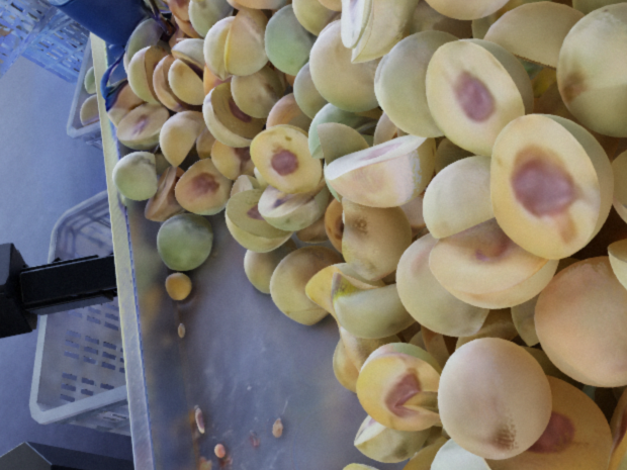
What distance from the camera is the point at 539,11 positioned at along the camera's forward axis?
37.7cm

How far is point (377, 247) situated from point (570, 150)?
0.184 meters

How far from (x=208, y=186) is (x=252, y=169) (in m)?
0.065

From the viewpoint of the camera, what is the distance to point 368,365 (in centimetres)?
48.5

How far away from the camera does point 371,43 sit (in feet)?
1.475

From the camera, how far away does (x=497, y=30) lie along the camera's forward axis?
0.387 metres

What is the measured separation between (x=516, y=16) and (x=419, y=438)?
0.292 metres

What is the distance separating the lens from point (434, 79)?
407 mm

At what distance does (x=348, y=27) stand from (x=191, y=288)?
16.17 inches

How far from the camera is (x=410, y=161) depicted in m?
0.456

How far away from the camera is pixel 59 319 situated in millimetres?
1197

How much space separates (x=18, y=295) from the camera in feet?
3.222

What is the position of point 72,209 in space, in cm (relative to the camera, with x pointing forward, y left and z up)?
(125.7, 39.8, 4.2)

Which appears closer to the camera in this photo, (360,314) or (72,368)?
(360,314)

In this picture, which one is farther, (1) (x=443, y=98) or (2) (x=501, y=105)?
(1) (x=443, y=98)

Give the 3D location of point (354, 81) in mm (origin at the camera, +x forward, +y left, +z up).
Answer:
(553, -30, 113)

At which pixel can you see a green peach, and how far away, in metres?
(186, 231), 0.815 metres

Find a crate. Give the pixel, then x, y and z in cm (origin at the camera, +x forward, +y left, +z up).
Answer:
[114,400], at (102.2, 26.5, -22.1)

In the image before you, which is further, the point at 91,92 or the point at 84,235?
the point at 91,92
